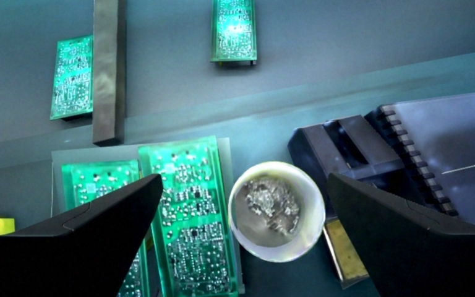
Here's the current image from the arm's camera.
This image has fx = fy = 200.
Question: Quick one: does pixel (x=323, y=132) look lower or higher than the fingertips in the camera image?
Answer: In the camera image, pixel (x=323, y=132) appears higher than the fingertips.

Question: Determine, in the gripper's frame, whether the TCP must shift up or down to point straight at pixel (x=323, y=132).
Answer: Go down.

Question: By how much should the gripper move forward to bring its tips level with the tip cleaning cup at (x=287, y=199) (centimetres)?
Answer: Approx. 13.4 centimetres.

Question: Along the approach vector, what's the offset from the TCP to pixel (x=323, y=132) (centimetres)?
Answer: 14.2 centimetres more.

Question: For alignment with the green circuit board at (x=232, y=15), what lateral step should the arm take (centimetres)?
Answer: From here, 1.6 centimetres to the left.

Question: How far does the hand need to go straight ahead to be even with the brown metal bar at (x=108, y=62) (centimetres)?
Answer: Still 30.0 centimetres.

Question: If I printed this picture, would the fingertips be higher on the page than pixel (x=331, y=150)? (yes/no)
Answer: No.

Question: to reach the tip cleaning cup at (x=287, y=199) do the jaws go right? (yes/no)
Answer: Yes

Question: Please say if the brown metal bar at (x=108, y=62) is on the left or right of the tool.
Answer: Left, no doubt.

